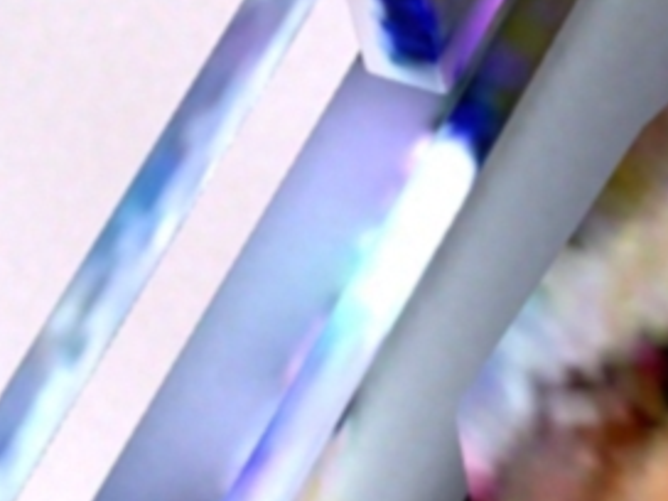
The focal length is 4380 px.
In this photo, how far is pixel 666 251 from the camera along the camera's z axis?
94.6 cm

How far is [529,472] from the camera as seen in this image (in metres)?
0.924

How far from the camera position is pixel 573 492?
3.024 feet

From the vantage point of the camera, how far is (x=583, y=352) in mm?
936

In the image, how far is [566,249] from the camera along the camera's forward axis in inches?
37.32

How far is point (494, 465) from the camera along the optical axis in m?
0.924

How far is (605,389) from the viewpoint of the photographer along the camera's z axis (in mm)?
932

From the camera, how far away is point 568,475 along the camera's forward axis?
3.030 ft
